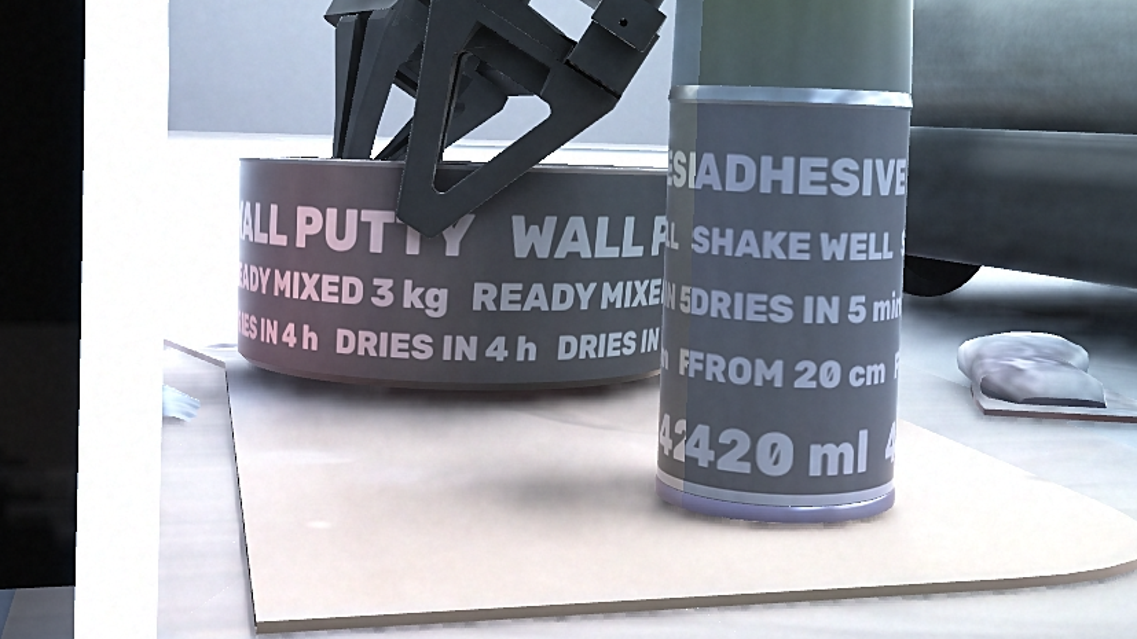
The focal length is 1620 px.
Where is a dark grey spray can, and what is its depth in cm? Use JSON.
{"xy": [758, 384], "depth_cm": 40.2}
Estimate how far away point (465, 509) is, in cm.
41.1
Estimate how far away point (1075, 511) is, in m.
0.431
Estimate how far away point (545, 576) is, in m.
0.354
